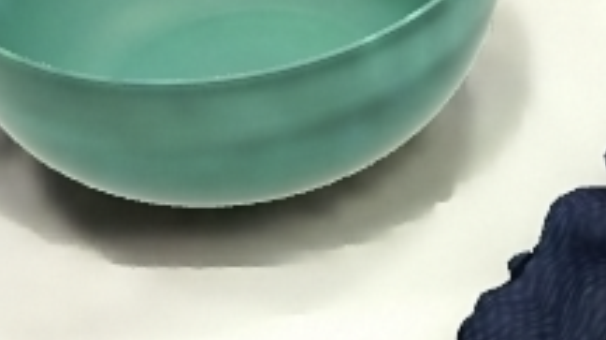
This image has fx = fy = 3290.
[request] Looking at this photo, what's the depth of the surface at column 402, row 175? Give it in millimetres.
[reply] The camera is 946 mm from the surface at column 402, row 175.
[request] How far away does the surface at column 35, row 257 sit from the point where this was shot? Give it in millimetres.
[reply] It's roughly 932 mm from the lens.
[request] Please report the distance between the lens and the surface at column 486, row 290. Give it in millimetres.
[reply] Maybe 878 mm.
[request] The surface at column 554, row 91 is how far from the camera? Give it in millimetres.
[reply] Somewhere near 971 mm.
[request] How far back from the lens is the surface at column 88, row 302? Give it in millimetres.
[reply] Roughly 914 mm.
